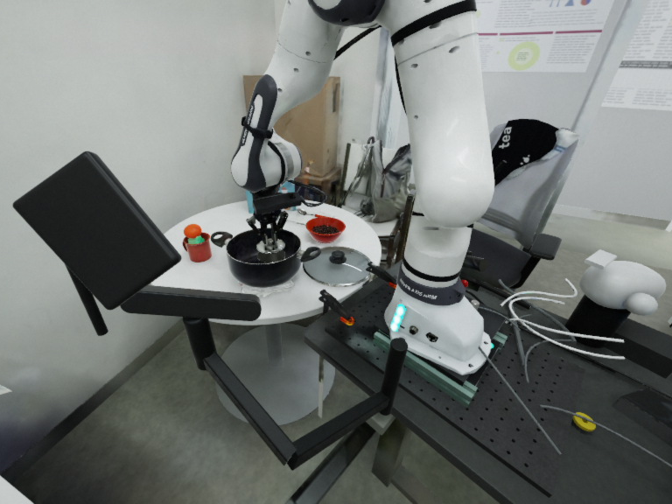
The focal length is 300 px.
direct distance point (9, 351)–the backpack @ (391, 200) ... 1.74 m
the backpack @ (391, 200) range from camera ... 1.68 m
measured depth of point (493, 241) ... 1.84 m
